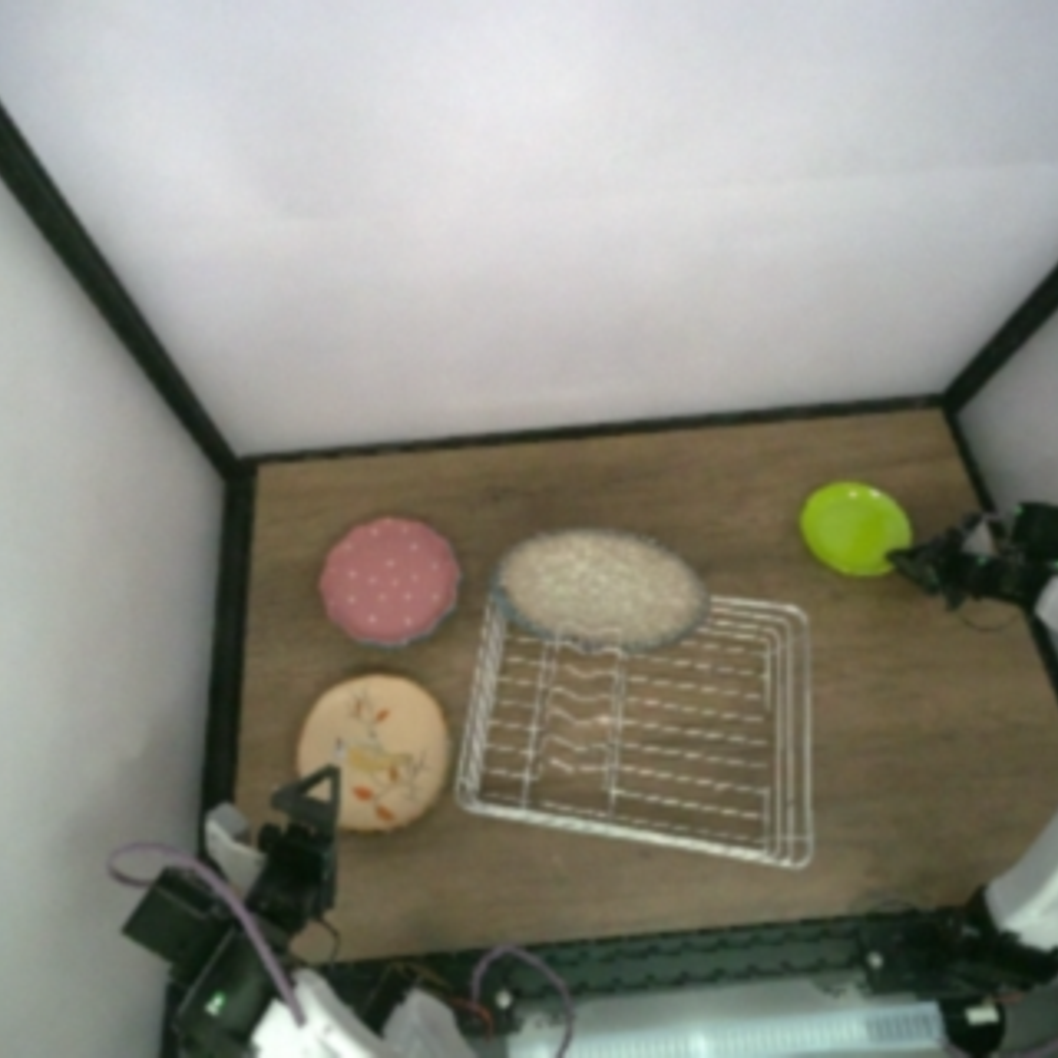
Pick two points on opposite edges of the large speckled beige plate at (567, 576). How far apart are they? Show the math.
Real size ≈ 26.7 cm
Edge pixels: (490, 590), (707, 590)
Size in pixels = 707 − 490 = 217 px
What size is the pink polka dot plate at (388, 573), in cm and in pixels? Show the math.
Real size ≈ 19.1 cm
Edge pixels: (342, 627), (435, 534)
Size in pixels = √((435 − 342)² + (627 − 534)²) = 132 px
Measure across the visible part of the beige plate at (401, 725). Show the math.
Real size ≈ 19.5 cm
Edge pixels: (371, 674), (371, 829)
Size in pixels = 829 − 674 = 155 px
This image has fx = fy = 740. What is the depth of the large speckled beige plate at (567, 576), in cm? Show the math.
Distance = focal length × real size / size in pixels = 740 × 26.7 / 217 = 91.1 cm
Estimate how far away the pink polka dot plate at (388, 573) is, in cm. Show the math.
Distance = focal length × real size / size in pixels = 740 × 19.1 / 132 = 107.1 cm
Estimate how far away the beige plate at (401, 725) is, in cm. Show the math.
Distance = focal length × real size / size in pixels = 740 × 19.5 / 155 = 93.1 cm
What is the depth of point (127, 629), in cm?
86.6
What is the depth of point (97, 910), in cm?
75.2
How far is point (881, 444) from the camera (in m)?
1.166
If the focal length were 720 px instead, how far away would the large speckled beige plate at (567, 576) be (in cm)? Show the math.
Distance = focal length × real size / size in pixels = 720 × 26.7 / 217 = 88.6 cm
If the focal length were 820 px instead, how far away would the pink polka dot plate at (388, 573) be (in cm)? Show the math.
Distance = focal length × real size / size in pixels = 820 × 19.1 / 132 = 118.7 cm
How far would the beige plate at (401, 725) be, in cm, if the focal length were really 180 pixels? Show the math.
Distance = focal length × real size / size in pixels = 180 × 19.5 / 155 = 22.6 cm
